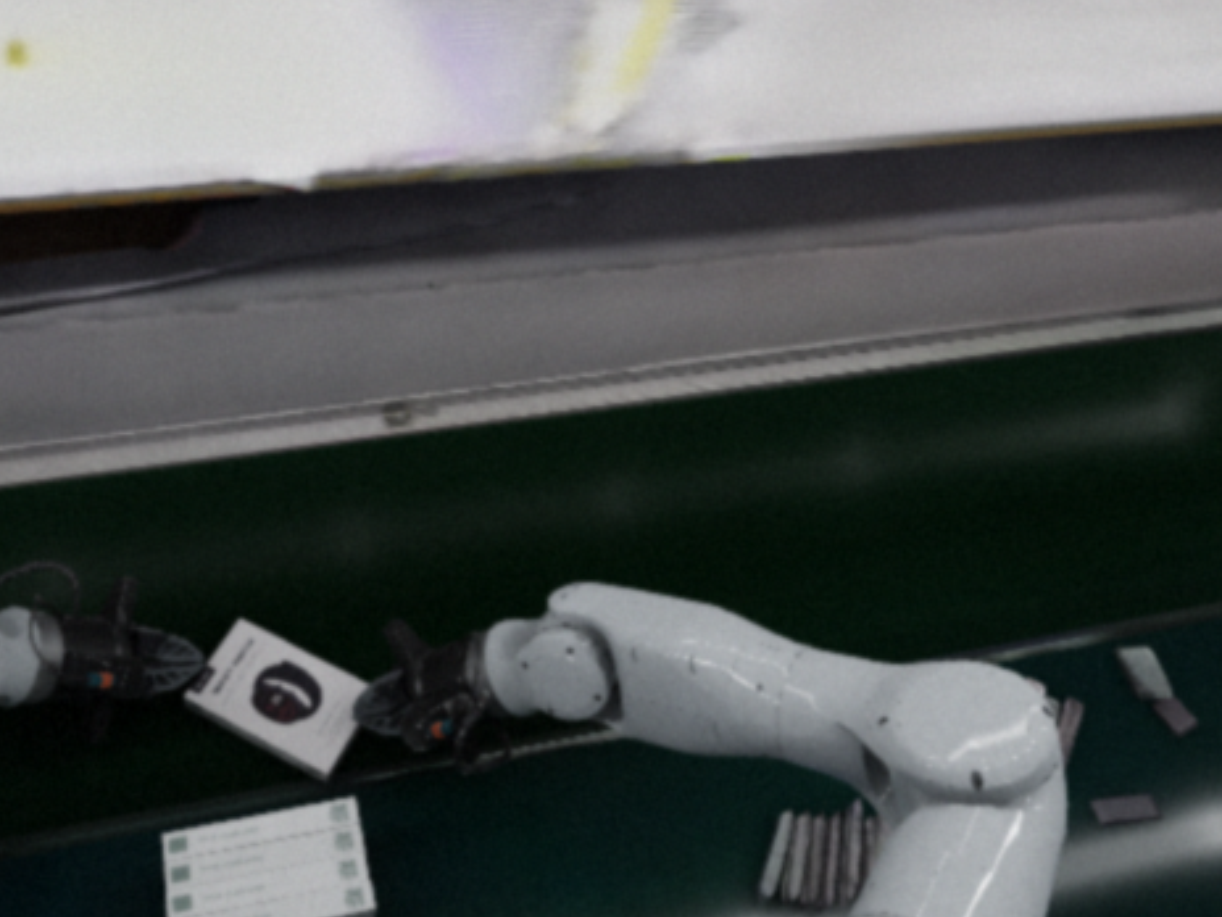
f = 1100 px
[INFO] measured depth of the white watch box at (312, 712) (centimeters): 107.0
[INFO] object length the white watch box at (312, 712) (centimeters): 16.4
[INFO] required jaw opening for the white watch box at (312, 712) (centimeters): 10.2
